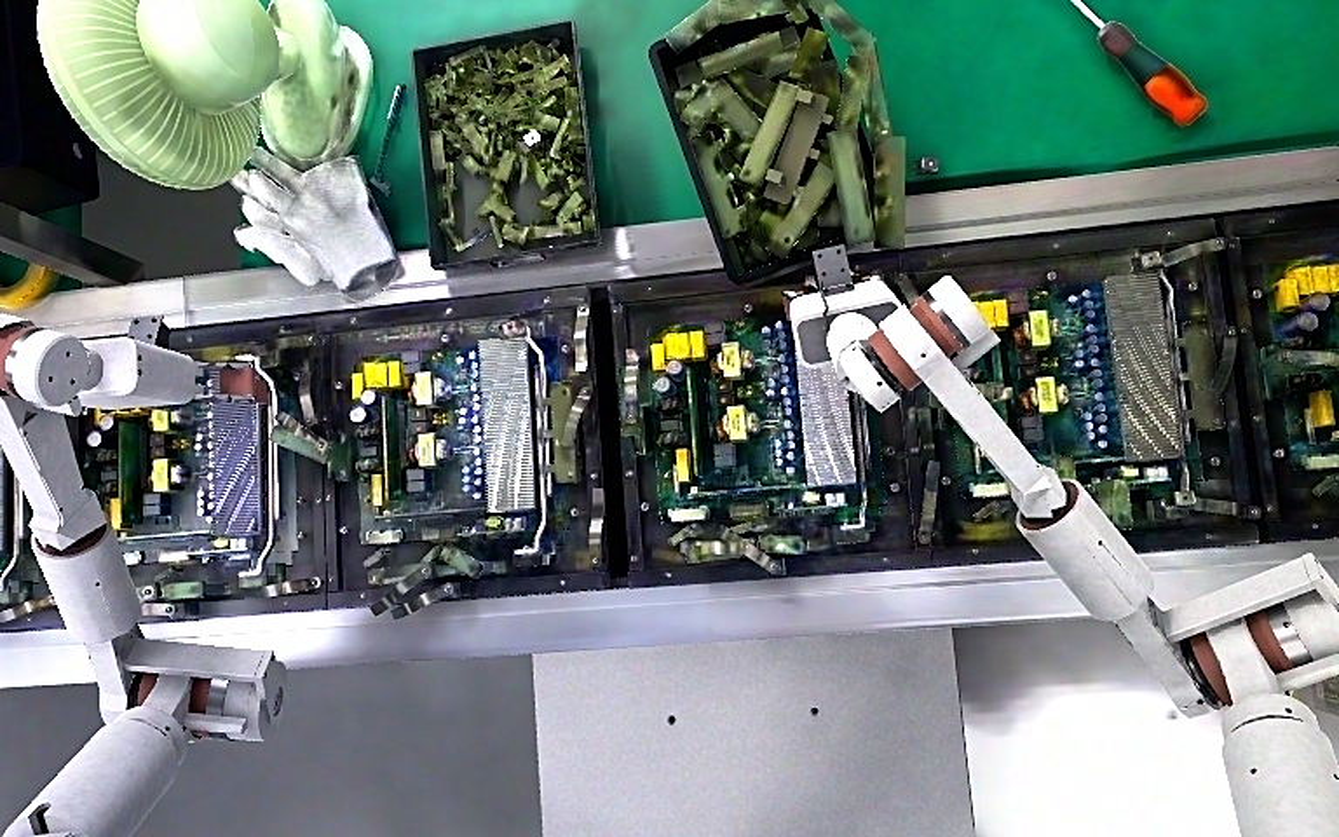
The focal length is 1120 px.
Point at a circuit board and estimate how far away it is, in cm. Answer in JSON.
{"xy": [729, 431], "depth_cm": 110.1}
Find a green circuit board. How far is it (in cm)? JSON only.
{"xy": [485, 422], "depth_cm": 112.7}
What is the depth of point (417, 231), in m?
1.189
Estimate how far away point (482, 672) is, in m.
1.911
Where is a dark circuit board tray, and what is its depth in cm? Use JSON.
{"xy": [468, 569], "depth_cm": 110.2}
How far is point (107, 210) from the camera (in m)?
2.126
